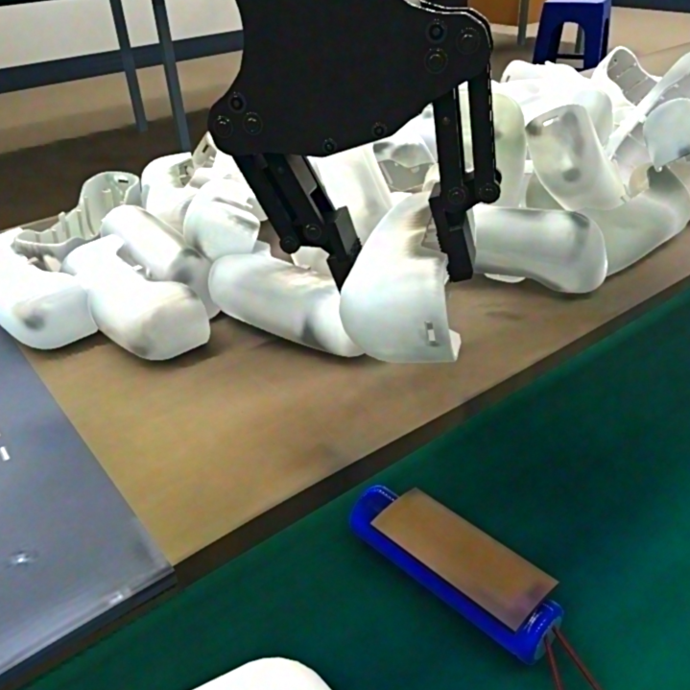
In this image, the depth of the white casing seen at (395, 278) is roughly 7.4 in.
The battery seen at (500, 581) appears at a camera distance of 7.1 in.
The spot at pixel (588, 198) sits deeper in the scene than the spot at pixel (249, 409), by 2.2 in.
